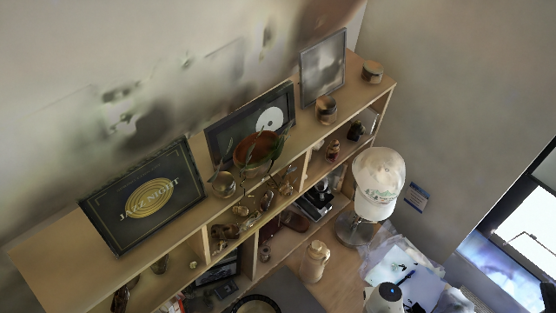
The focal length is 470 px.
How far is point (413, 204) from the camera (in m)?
2.083
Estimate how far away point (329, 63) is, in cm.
142.8
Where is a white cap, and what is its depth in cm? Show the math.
Pixel: (373, 181)
Edge pixels: (378, 147), (378, 220)
Size in pixels = 220 - 147 = 73 px
True size ~ 26.1 cm
Distance = focal length * true size / size in pixels = 470 * 26.1 / 73 = 168.0 cm
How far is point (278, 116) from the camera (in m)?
1.338
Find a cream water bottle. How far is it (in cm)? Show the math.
Pixel: (312, 274)
Edge pixels: (302, 261), (323, 268)
Size in pixels = sqrt((323 - 302)**2 + (268 - 261)**2) = 22 px
True size ~ 8.6 cm
Distance = focal length * true size / size in pixels = 470 * 8.6 / 22 = 183.7 cm
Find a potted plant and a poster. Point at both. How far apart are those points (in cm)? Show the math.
Potted plant: pixel (248, 149), depth ~ 122.4 cm
Poster: pixel (109, 203), depth ~ 102.5 cm
Difference in the image plane ~ 31.8 cm
Depth difference = 122.4 - 102.5 = 19.9 cm
Total distance = sqrt(difference in the image plane**2 + depth difference**2) = sqrt(31.8**2 + 19.9**2) = 37.5 cm
